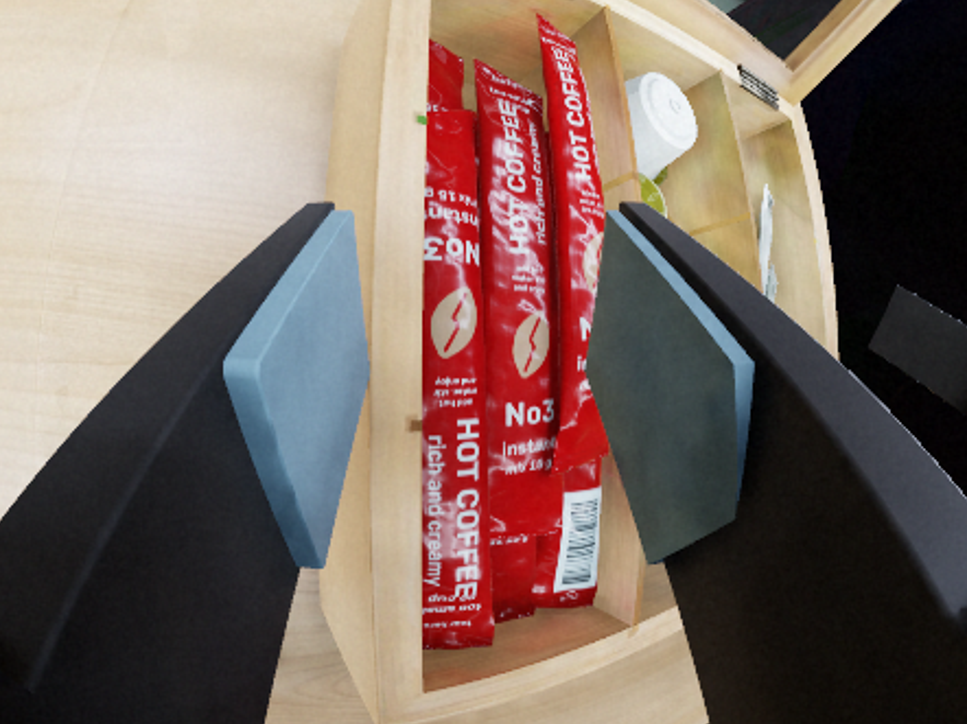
Q: sideways and vertical correction to aim the gripper at the red coffee sachet seen at <574, 565> in m? Roughly is fine.
A: right by 0.03, down by 0.10
Q: Which way is the spot at <134, 154> from the fingertips, left or right, and how far in m? Roughly is fine.
A: left by 0.12
Q: Please find the distance between the spot at <362, 180> and the gripper's fingertips. In m, please. Roughly is fine. Number only.
A: 0.06
Q: depth from camera for the spot at <134, 154>
In m, please. Roughly is fine. Number only.
A: 0.15
Q: Where does the spot at <753, 112> sit laterally compared with the fingertips in m? Roughly is fine.
A: right by 0.15
Q: Along the tool's pointing axis, how far past the tip is the spot at <753, 112> in m? Roughly is fine. Number only.
A: 0.16
Q: vertical offset, wrist-cam image, gripper line to the spot at <753, 112>
In m, please. Roughly is fine.
A: up by 0.02
